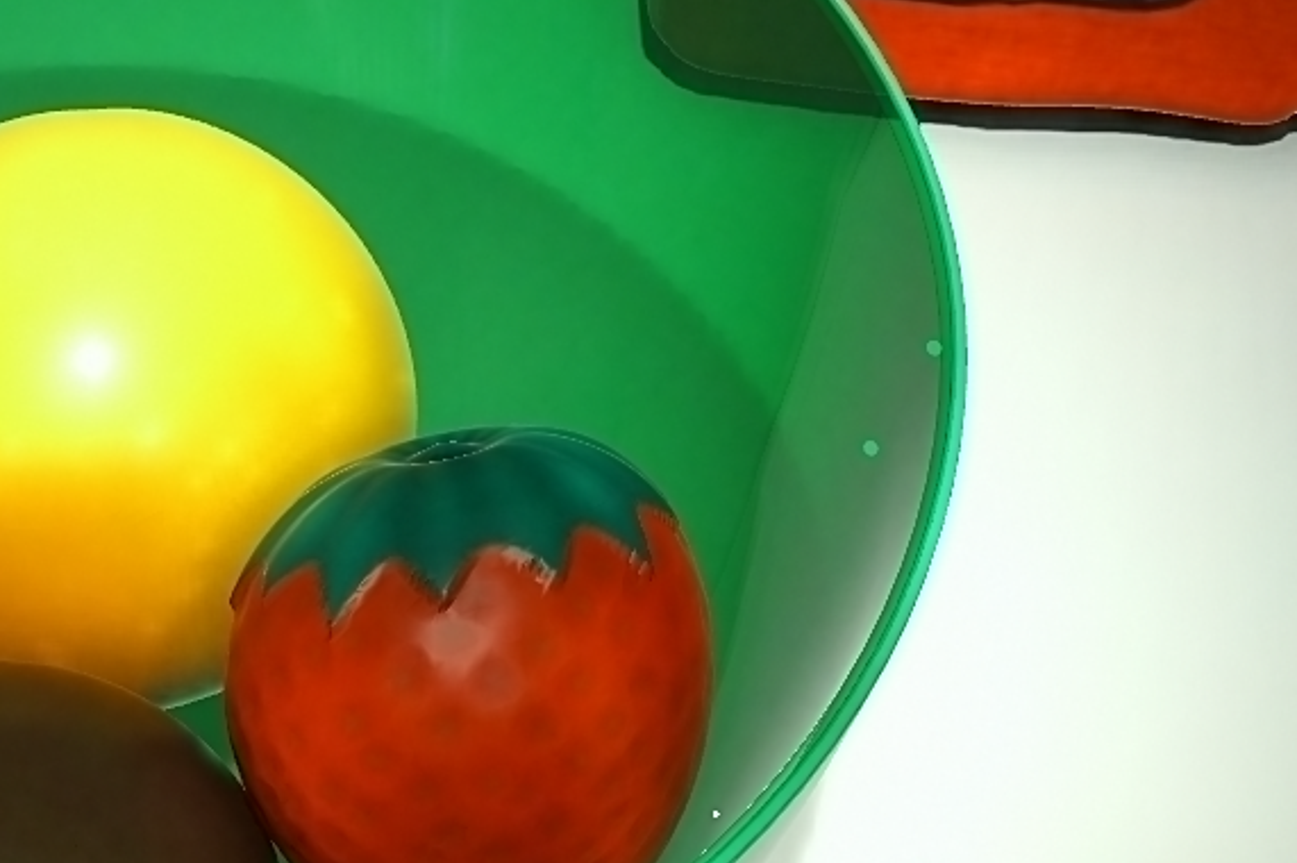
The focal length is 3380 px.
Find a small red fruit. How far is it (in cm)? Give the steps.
Pixel: (446, 807)
Edge pixels: (227, 720), (713, 679)
Apparent size = sqrt((713 - 227)**2 + (720 - 679)**2) = 488 px
True size ~ 4.1 cm
Distance = focal length * true size / apparent size = 3380 * 4.1 / 488 = 28.4 cm
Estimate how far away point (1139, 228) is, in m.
0.38
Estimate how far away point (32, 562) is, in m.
0.30
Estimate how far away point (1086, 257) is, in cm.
37.9
